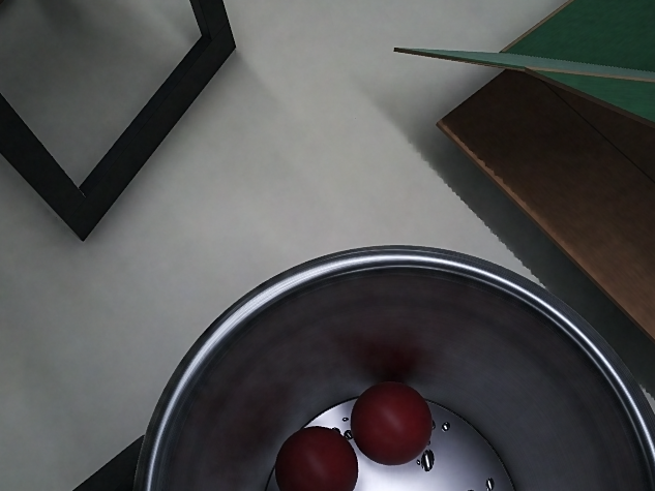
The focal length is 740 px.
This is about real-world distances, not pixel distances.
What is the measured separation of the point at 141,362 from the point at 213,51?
4.61 inches

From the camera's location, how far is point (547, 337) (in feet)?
0.348

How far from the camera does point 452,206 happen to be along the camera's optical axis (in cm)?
25.7

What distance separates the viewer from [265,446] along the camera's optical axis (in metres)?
0.147

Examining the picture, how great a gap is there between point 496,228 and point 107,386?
13.9cm

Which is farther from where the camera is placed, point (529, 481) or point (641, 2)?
point (641, 2)

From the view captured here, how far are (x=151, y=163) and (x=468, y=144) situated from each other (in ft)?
0.378

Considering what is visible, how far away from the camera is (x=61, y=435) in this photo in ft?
0.772

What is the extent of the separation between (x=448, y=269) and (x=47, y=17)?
0.839ft

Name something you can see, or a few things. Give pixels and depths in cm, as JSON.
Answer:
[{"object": "stand", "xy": [16, 151], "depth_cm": 20.9}, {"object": "ball", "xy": [377, 418], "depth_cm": 14.6}]

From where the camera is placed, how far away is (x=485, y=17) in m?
0.288

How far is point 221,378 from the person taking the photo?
10.9 cm

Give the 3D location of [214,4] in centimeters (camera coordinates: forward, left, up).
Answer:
(26.2, 4.0, 8.5)

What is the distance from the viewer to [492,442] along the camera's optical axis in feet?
0.518

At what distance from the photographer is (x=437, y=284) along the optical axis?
110 mm

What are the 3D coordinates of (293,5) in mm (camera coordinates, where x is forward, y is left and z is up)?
(297, 14, 96)

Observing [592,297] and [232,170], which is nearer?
[592,297]
